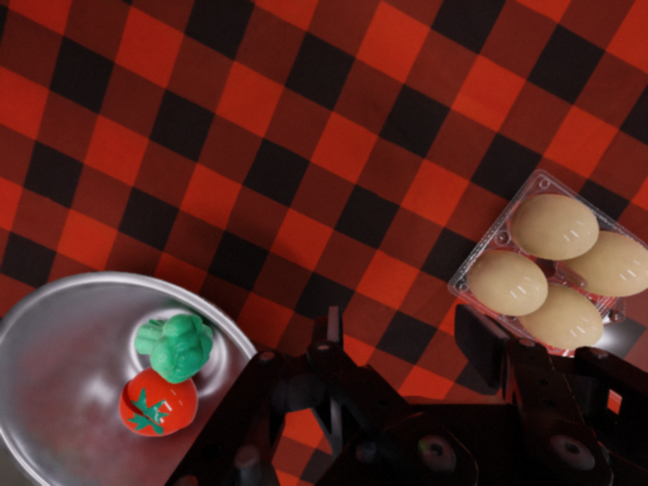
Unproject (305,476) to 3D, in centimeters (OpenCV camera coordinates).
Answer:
(-1.9, 23.2, 31.4)

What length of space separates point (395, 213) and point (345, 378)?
7.25 inches

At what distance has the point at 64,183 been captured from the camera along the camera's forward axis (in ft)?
0.836

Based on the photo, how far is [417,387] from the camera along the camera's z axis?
29.0 centimetres

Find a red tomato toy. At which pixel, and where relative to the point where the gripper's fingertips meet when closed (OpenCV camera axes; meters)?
(158, 402), offset (-0.167, 0.084, 0.081)

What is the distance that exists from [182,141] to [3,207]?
0.532 ft

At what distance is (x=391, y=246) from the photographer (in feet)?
0.856

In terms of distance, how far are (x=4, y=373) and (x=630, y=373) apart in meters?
0.334

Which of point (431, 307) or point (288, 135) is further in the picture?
point (431, 307)

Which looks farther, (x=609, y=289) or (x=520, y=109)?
(x=520, y=109)

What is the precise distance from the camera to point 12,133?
24.7 centimetres

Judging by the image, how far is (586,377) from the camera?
10.3cm

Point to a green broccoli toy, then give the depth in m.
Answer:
[180, 349], 0.235 m

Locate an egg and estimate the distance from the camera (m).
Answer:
(531, 221), 0.208 m

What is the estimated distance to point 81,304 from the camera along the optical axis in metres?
0.232

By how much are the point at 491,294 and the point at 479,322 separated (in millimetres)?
93

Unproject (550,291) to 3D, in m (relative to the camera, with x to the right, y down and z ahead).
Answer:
(0.162, 0.035, 0.227)

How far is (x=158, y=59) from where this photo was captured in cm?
23.3

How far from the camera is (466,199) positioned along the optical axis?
252 millimetres
